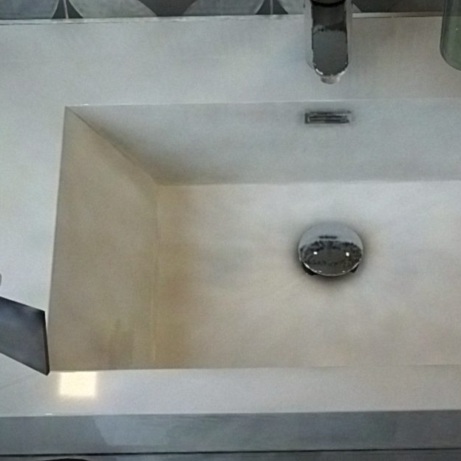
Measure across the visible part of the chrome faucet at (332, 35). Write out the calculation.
Real size ≈ 5.0 cm
Endpoints: (304, 35), (352, 35)
Size in pixels = 352 − 304 = 48 px
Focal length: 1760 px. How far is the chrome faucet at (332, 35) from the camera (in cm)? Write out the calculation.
Depth = focal length × real size / size in pixels = 1760 × 5.0 / 48 = 183.3 cm
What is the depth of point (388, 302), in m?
1.85
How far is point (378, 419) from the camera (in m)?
1.64
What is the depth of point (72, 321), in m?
1.73
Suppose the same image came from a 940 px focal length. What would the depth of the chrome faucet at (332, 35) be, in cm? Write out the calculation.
Depth = focal length × real size / size in pixels = 940 × 5.0 / 48 = 97.9 cm
